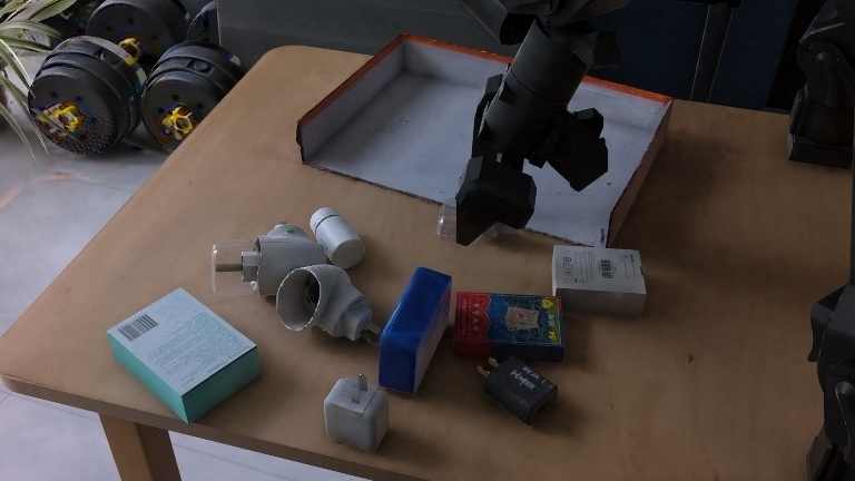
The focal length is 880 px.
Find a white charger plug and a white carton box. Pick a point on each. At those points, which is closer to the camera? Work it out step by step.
White charger plug: at (367, 408), depth ~ 62.2 cm
White carton box: at (599, 278), depth ~ 75.4 cm
Compare the depths: 62.2 < 75.4
Answer: white charger plug
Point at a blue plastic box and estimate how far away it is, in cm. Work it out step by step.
Position in the image: (406, 337)
Edges: (387, 388), (440, 272)
Size in the image = sqrt((440 - 387)**2 + (388 - 272)**2) = 128 px
Physical size ~ 10.1 cm
Depth = focal length * physical size / size in the image = 880 * 10.1 / 128 = 69.4 cm
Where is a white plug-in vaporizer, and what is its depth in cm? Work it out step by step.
Position in the image: (334, 305)
Edges: (277, 292), (367, 306)
Size in the image = sqrt((367 - 277)**2 + (306 - 292)**2) = 91 px
Physical size ~ 7.4 cm
Depth = focal length * physical size / size in the image = 880 * 7.4 / 91 = 71.6 cm
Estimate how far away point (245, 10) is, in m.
1.566
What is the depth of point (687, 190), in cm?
90.0
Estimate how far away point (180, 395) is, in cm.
64.1
